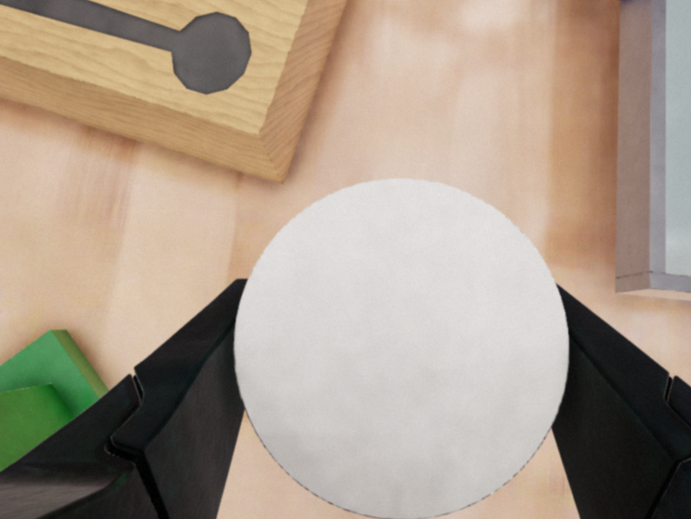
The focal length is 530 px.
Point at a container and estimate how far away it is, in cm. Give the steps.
Position in the image: (390, 384)
Endpoints: (234, 349), (569, 349)
Span in pixels = 569 - 234 = 335 px
Physical span ≈ 5.8 cm
Depth = focal length * physical span / span in pixels = 530 * 5.8 / 335 = 9.2 cm
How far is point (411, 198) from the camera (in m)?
0.096
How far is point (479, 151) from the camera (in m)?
0.247
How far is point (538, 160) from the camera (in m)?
0.248
